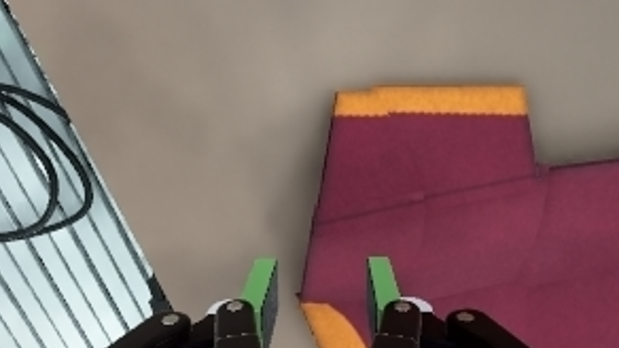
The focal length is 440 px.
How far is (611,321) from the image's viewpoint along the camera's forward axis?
25.5 centimetres

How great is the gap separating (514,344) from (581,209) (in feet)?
0.488

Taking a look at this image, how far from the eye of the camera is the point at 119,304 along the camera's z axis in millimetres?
412

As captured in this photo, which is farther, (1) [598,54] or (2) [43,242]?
(2) [43,242]

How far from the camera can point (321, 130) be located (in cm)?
23.7

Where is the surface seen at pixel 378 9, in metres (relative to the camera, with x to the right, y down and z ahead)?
(0.035, -0.083, 0.218)

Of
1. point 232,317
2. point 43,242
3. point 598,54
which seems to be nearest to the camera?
point 232,317

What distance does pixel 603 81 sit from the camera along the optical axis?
0.735 feet

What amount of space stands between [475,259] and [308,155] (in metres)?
0.110

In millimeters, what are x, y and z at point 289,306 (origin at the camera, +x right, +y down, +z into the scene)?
(-11, 79, 269)

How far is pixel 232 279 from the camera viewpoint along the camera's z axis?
26.5 centimetres

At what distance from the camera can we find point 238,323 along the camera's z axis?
13.2 cm

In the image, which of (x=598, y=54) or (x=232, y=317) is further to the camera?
(x=598, y=54)

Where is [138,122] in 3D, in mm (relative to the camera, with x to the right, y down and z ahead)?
(-90, -28, 240)

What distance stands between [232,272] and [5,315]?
0.931ft

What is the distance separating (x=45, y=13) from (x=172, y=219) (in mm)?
123

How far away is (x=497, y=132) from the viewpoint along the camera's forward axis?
0.219 meters

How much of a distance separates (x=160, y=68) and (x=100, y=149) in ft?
0.184

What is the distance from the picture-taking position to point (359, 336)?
268mm

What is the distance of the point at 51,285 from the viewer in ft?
1.347

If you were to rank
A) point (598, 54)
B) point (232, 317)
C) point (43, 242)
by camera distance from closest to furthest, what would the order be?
point (232, 317) → point (598, 54) → point (43, 242)

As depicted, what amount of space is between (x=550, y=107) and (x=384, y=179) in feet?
0.331
